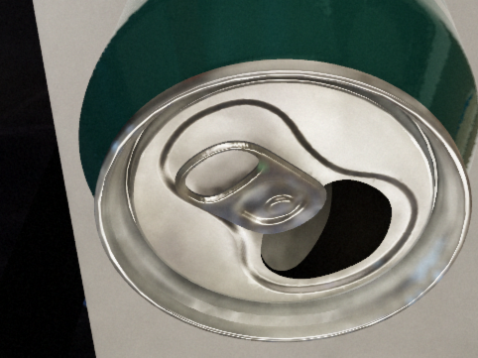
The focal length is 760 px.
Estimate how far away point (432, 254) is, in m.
0.116
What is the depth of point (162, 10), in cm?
10.7
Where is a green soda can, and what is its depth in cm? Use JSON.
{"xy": [287, 56], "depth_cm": 9.7}
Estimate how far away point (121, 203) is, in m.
0.114
